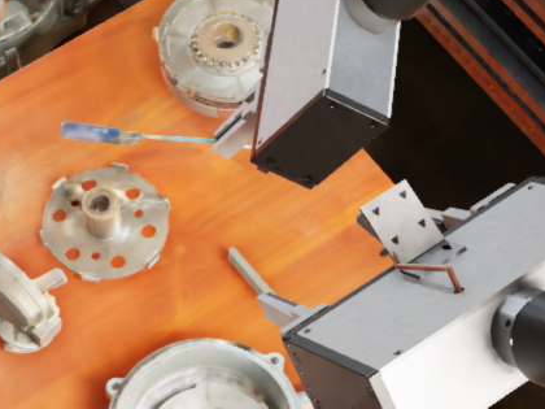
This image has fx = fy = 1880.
width of the grey round plate near <103, 230>? Use m.

0.09 m

What's the camera's distance to the blue handled screwdriver? Use m.

1.23 m

